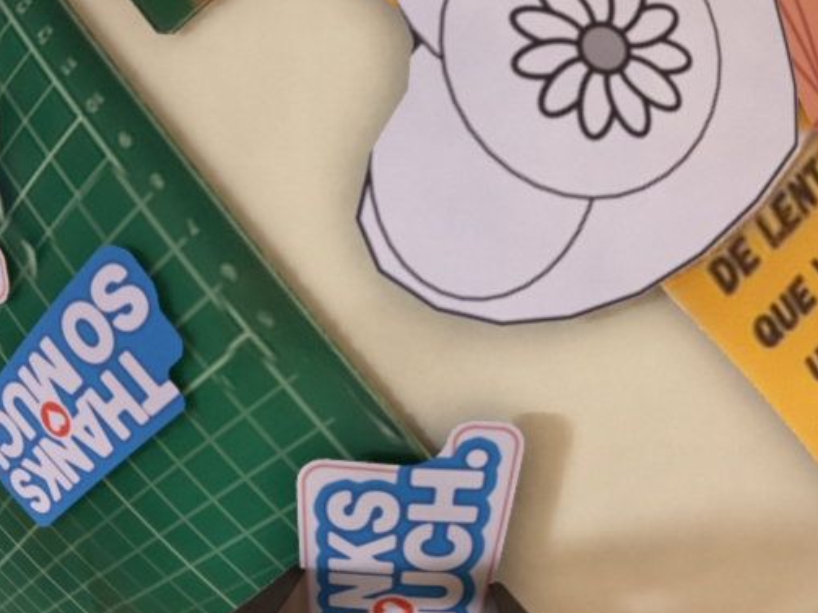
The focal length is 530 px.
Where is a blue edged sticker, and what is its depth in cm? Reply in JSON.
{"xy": [96, 400], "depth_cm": 9.2}
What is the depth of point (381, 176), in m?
0.07
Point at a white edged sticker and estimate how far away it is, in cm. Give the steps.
Location: (395, 545)
Edge pixels: (299, 540), (494, 579)
Size in the image = √((494 − 299)² + (579 − 540)²) = 199 px
Real size ≈ 3.8 cm
Depth = focal length × real size ÷ size in the image = 530 × 3.8 ÷ 199 = 10.1 cm
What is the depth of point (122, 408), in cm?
9.2
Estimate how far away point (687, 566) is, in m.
0.11
